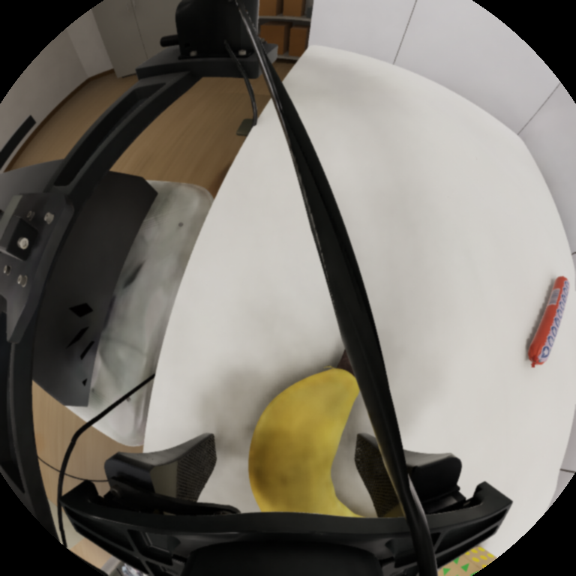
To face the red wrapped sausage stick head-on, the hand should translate 0.273 m right and 0.053 m up.
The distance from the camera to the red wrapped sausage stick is 0.138 m.
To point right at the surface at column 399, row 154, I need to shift 0.123 m right and 0.254 m up.
